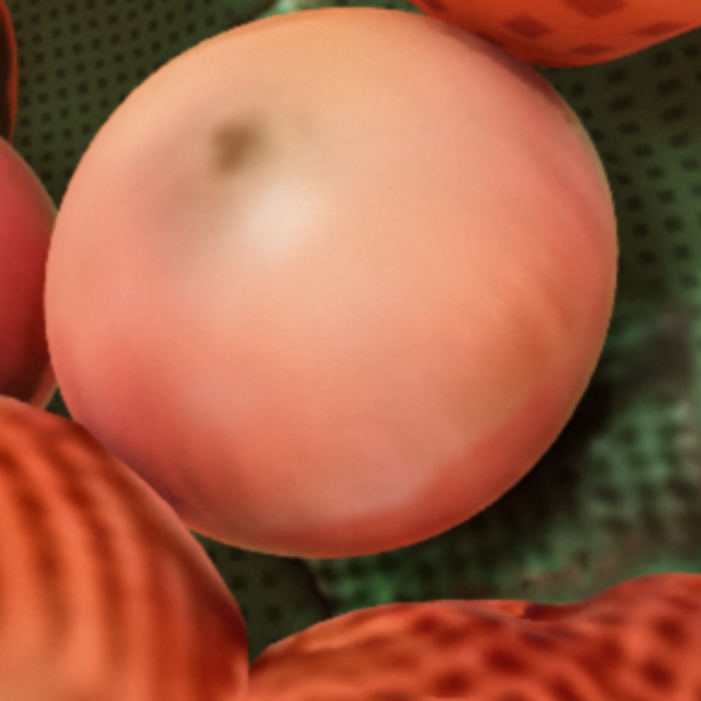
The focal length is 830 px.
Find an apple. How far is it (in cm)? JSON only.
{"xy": [386, 174], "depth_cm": 9.4}
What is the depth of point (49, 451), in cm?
10.4
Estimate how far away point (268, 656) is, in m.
0.11
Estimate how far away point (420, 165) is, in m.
0.10
